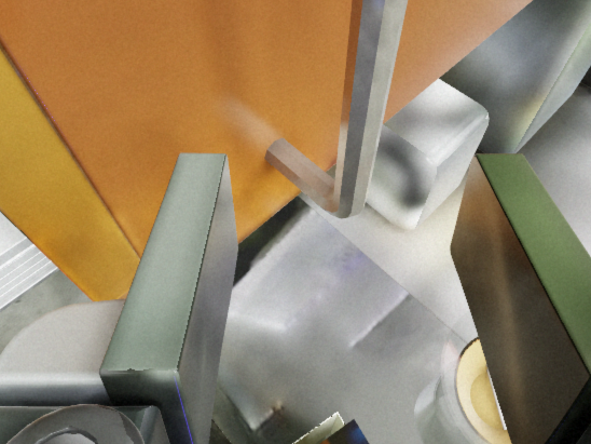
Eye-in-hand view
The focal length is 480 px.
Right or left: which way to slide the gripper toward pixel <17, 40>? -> Measured against the claw, pixel <17, 40> lies left.
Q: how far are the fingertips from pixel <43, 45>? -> Pixel <43, 45> lies roughly 5.7 centimetres from the fingertips.
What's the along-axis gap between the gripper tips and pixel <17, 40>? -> Along the tool axis, pixel <17, 40> sits beyond the tool tip by 1.4 centimetres.
